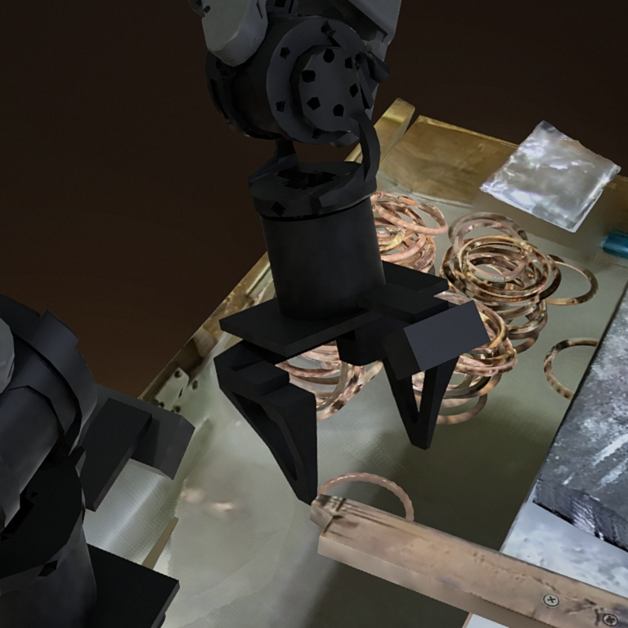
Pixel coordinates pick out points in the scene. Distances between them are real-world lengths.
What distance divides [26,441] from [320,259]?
321 millimetres

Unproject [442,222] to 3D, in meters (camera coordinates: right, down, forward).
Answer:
(0.081, -0.058, 1.079)

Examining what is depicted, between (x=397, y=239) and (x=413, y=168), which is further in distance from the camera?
(x=413, y=168)

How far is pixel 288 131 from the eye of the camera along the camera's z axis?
819 mm

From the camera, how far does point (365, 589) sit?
896mm

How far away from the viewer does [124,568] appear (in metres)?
0.67

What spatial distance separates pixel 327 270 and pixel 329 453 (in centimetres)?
15.9

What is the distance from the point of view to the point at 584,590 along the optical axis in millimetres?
765

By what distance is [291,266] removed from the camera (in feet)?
2.81

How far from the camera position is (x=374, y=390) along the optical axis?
3.340 ft

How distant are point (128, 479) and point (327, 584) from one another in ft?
0.39

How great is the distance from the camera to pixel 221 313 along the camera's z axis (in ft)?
3.30

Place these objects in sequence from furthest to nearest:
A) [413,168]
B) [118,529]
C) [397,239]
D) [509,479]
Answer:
[413,168] → [397,239] → [509,479] → [118,529]

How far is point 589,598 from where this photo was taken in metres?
0.76

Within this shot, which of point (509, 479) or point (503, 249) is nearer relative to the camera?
point (509, 479)

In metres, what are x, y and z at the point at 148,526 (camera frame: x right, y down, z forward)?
(-0.089, 0.114, 0.918)

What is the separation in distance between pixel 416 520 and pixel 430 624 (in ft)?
0.24
